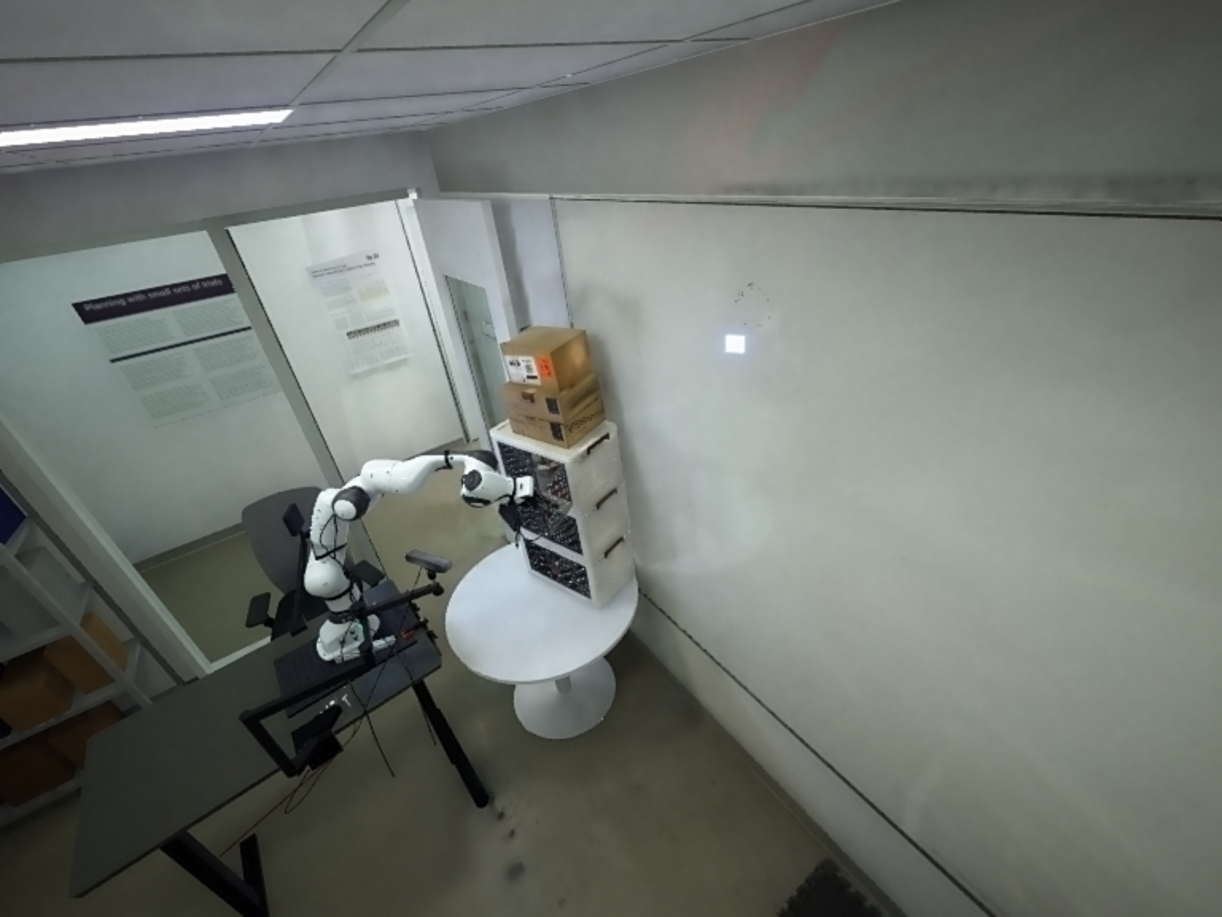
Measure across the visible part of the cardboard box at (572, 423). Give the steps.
Real span ≈ 37.8 cm
Edge pixels: (515, 433), (605, 418)
Span in pixels = √((605 - 515)² + (433 - 418)²) = 91 px
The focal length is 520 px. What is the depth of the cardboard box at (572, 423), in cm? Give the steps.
Distance from the camera = focal length · real span / span in pixels = 520 · 37.8 / 91 = 216.0 cm
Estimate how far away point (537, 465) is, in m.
2.351
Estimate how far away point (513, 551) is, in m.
2.789
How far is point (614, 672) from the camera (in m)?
2.921
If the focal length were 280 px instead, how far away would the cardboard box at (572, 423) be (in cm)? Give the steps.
Distance from the camera = focal length · real span / span in pixels = 280 · 37.8 / 91 = 116.3 cm
